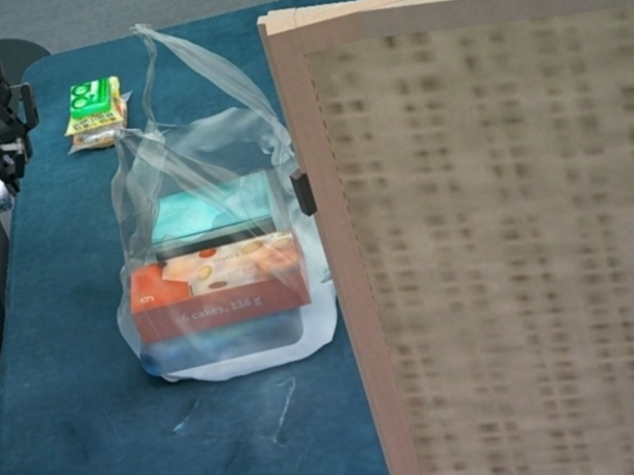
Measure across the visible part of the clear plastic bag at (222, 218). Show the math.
Actual size ≈ 44.3 cm
Edge pixels: (214, 54), (230, 378)
Apparent size = √((230 - 214)² + (378 - 54)²) = 324 px
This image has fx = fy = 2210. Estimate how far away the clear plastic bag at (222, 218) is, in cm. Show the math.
Distance from the camera = focal length × actual size / apparent size = 2210 × 44.3 / 324 = 302.2 cm
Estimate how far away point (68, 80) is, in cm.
366.1
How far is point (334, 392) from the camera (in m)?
2.958
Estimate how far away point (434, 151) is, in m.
2.004
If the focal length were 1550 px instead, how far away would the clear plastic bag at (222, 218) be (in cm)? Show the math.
Distance from the camera = focal length × actual size / apparent size = 1550 × 44.3 / 324 = 211.9 cm
